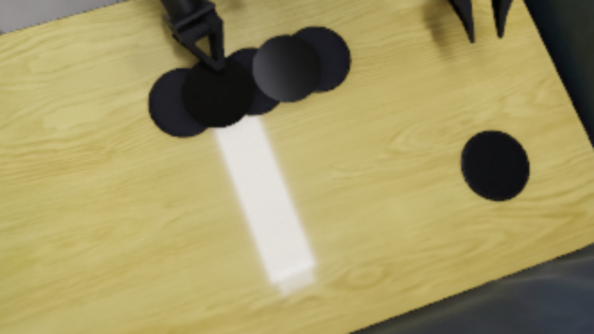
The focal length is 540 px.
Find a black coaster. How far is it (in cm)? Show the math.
Position in the image: (288, 81)
Opposite edges: (251, 68), (320, 68)
Apparent span = 320 − 251 = 69 px
True span ≈ 11.3 cm
Distance from the camera = focal length × true span / apparent span = 540 × 11.3 / 69 = 88.4 cm
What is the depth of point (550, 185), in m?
0.89
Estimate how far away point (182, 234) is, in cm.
82.8
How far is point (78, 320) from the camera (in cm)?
79.2
